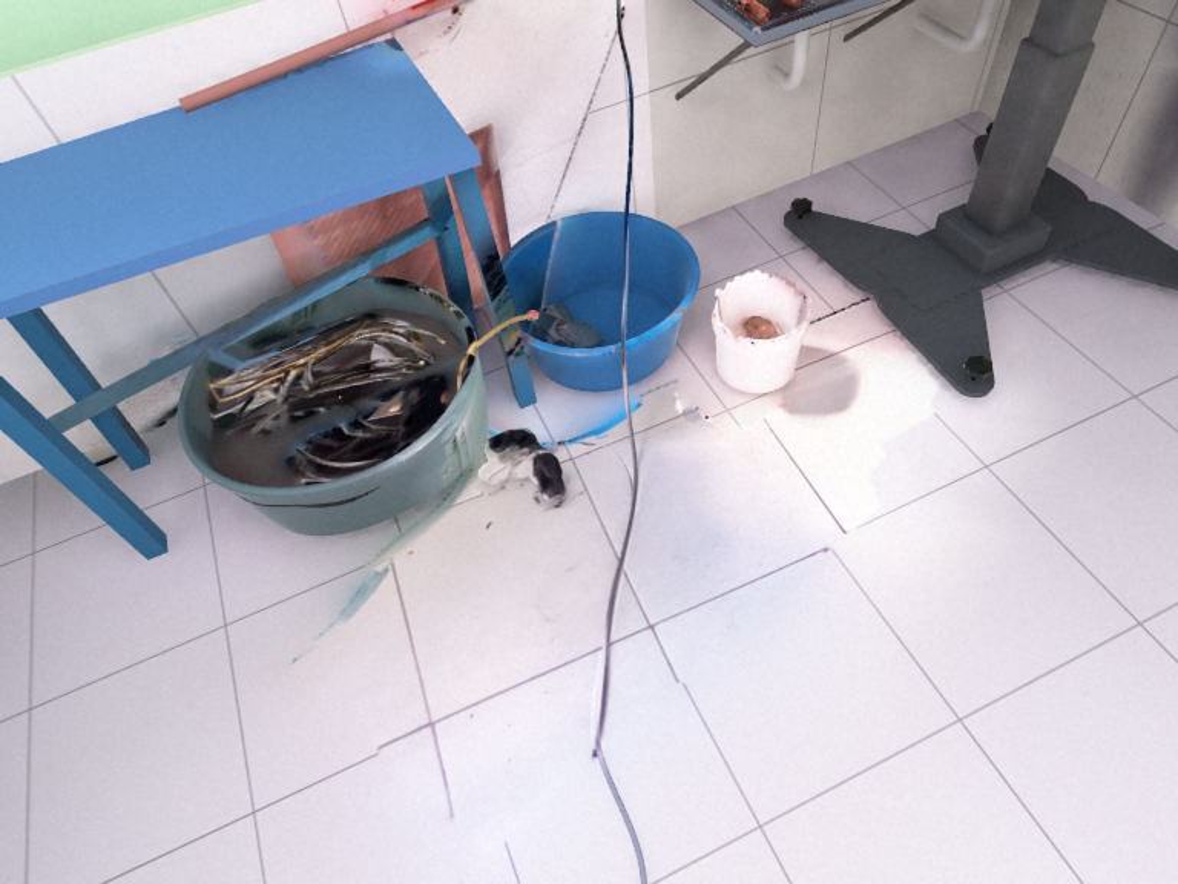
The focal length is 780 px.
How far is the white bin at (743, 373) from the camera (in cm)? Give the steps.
Real span ≈ 31.0 cm
Edges: (751, 392), (767, 273)
Span in pixels = √((767 - 751)² + (392 - 273)²) = 120 px
Distance from the camera = focal length × real span / span in pixels = 780 × 31.0 / 120 = 201.5 cm
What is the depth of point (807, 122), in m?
2.43
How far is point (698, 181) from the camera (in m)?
2.42
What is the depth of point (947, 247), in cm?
223.9
